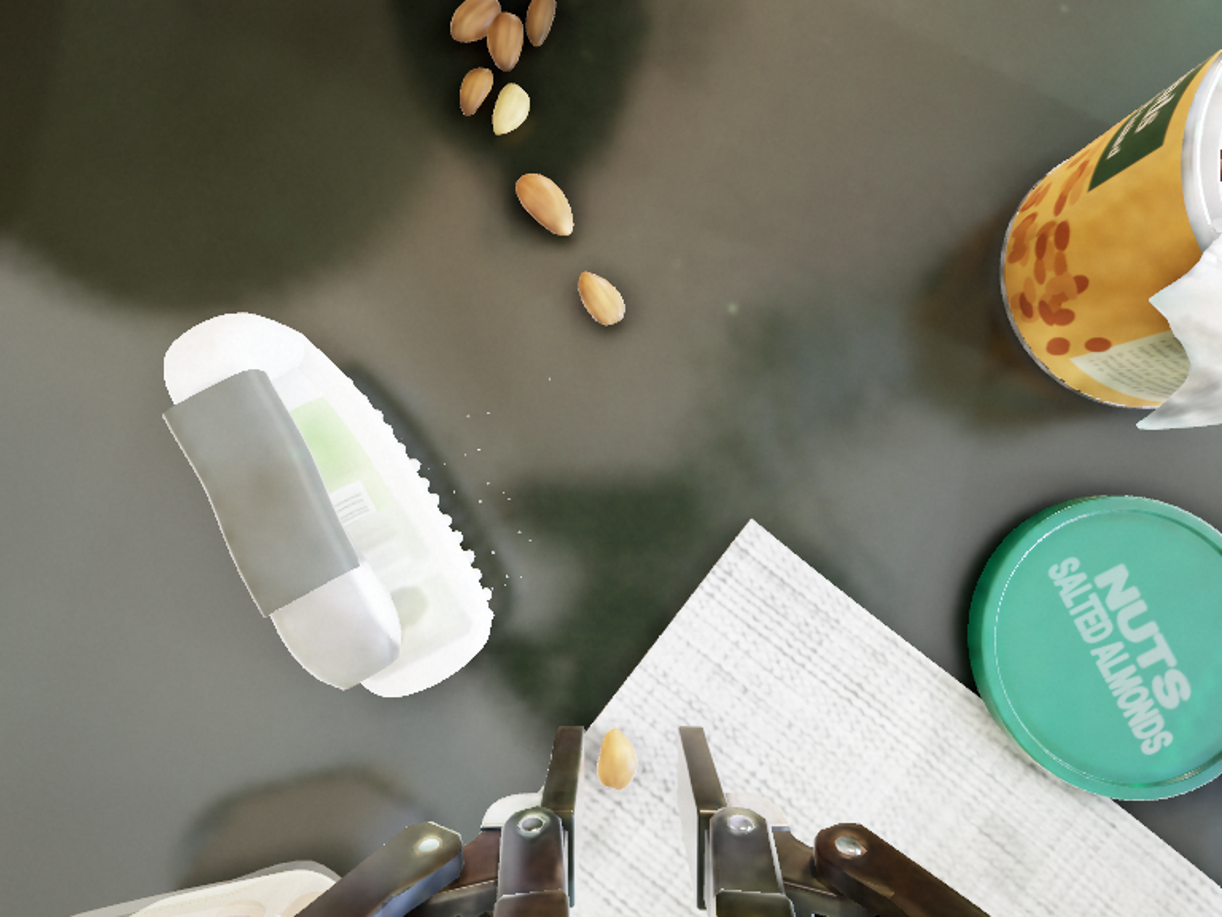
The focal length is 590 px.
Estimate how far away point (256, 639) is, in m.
0.180
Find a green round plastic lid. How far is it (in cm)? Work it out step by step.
Pixel: (1128, 628)
Opposite edges: (1094, 496), (1094, 794)
Apparent size = 794 - 496 = 298 px
Physical size ~ 8.6 cm
Depth = focal length * physical size / apparent size = 590 * 8.6 / 298 = 17.0 cm
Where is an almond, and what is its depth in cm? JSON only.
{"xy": [476, 15], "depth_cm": 18.2}
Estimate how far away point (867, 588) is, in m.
0.180
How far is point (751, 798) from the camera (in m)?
0.129
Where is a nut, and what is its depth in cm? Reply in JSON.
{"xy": [624, 764], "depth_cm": 16.8}
